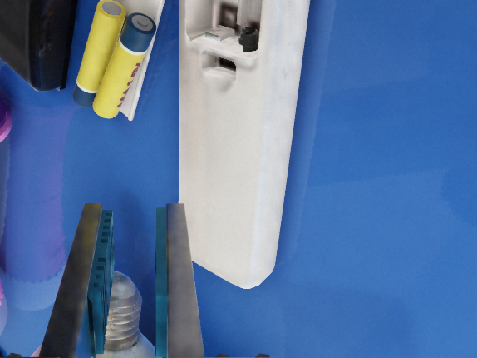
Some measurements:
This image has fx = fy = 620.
the surface at 184,109 left/right of gripper ... right
jaw tip to the yellow battery at pixel 110,90 distance ... 2 inches
